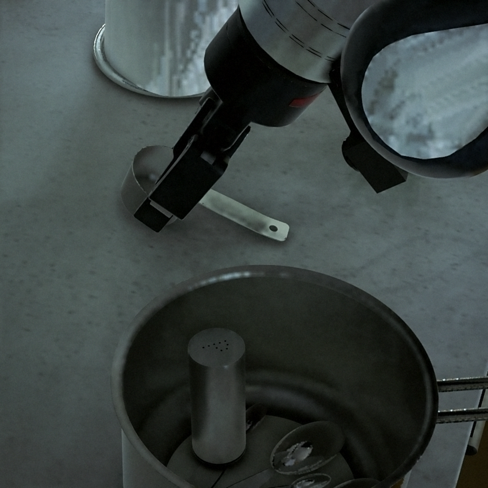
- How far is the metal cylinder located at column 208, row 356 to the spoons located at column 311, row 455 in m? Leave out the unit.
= 0.099
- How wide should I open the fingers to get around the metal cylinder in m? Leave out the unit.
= 0.032
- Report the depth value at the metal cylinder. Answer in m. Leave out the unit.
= 0.666
